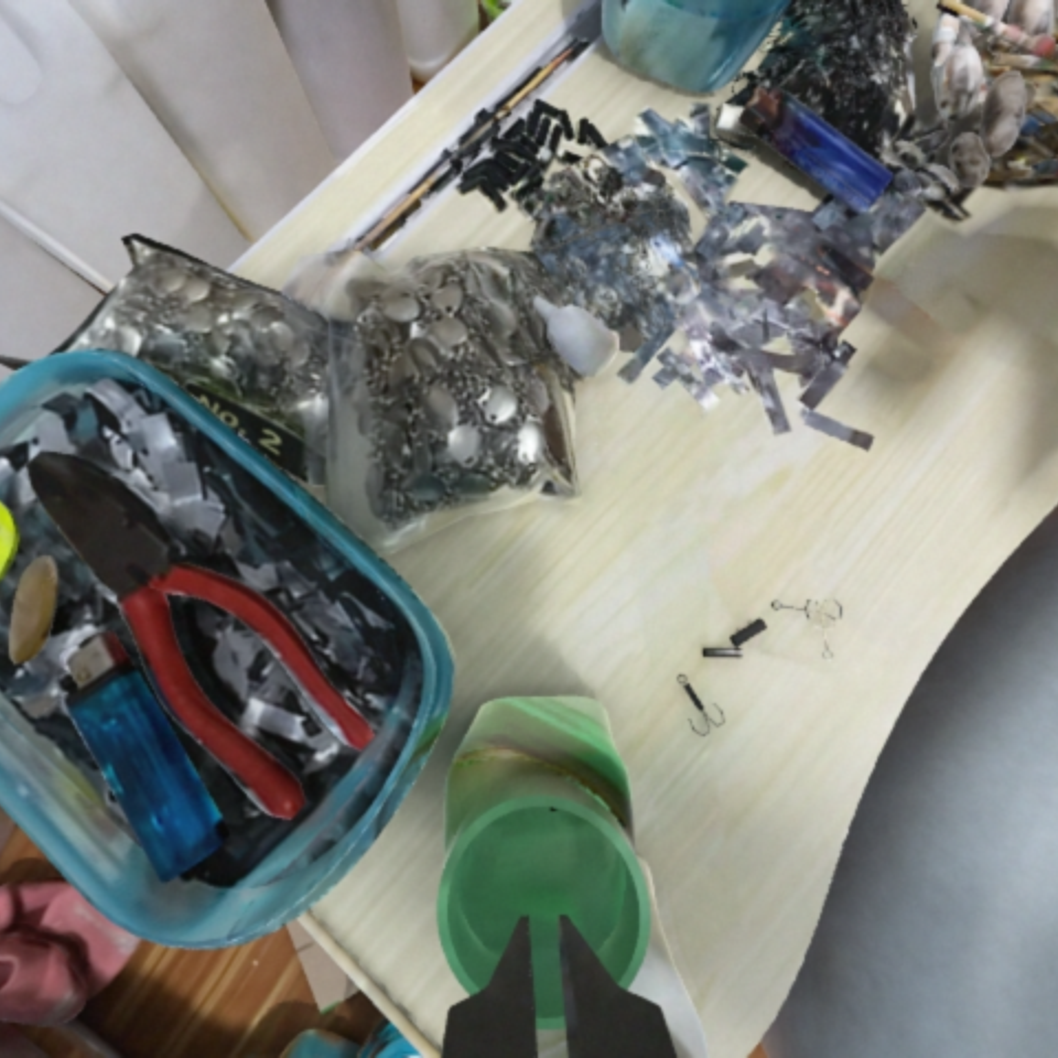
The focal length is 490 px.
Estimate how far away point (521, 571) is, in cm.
23.0
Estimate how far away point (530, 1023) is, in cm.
6.9
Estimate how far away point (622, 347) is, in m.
0.243
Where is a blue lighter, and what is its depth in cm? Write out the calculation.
Position in the image: (100, 704)
Opposite edges: (78, 644), (198, 861)
Span in the image = sqrt((198 - 78)^2 + (861 - 644)^2) = 248 px
Physical span ≈ 8.3 cm
Distance from the camera = focal length * physical span / span in the image = 490 * 8.3 / 248 = 16.4 cm
